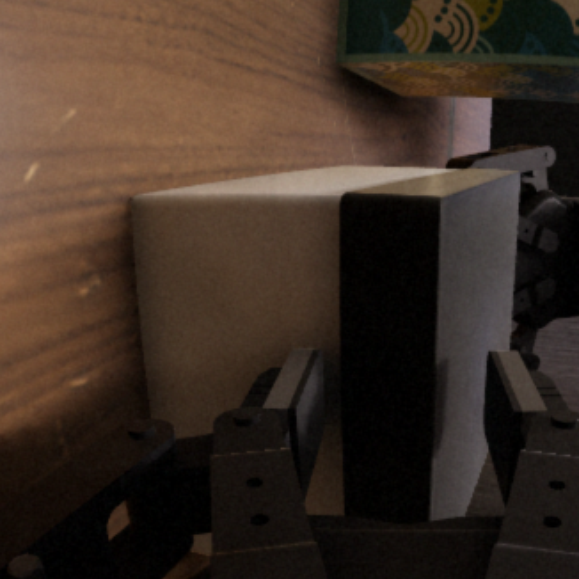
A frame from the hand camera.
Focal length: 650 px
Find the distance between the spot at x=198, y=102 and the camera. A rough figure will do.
approximately 20 cm
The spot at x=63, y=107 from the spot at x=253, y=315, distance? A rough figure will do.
approximately 7 cm
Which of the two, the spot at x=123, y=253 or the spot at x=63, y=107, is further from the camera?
the spot at x=123, y=253
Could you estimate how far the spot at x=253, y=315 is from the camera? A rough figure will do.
approximately 16 cm
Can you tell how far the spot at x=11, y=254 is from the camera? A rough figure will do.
approximately 14 cm
